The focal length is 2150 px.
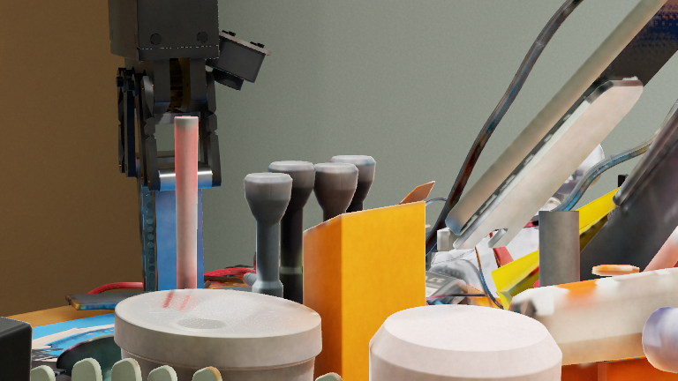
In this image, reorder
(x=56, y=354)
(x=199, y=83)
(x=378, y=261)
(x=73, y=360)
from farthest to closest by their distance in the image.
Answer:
1. (x=199, y=83)
2. (x=56, y=354)
3. (x=73, y=360)
4. (x=378, y=261)

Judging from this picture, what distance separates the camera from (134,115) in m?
1.107

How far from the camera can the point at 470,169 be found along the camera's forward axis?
1.032 m

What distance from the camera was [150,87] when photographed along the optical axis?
3.441ft

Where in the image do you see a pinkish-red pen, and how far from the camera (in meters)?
[186,159], 0.709 meters

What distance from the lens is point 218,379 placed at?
24.43 inches

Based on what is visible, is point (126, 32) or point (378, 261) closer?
point (378, 261)

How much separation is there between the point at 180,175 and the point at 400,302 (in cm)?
8.4

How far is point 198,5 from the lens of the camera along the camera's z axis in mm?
1047

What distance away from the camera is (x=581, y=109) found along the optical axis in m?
0.794

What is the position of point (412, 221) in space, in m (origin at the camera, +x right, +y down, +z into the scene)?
(0.024, 0.010, 0.706)

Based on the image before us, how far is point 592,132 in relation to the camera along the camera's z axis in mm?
829

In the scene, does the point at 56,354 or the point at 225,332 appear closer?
the point at 225,332

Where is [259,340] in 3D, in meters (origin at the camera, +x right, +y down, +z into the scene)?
(-0.024, 0.045, 0.646)

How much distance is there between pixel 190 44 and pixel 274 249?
0.330m

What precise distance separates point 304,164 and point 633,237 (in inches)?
6.91

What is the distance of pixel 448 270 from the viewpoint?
110.7cm

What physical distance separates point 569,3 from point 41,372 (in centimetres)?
46.1
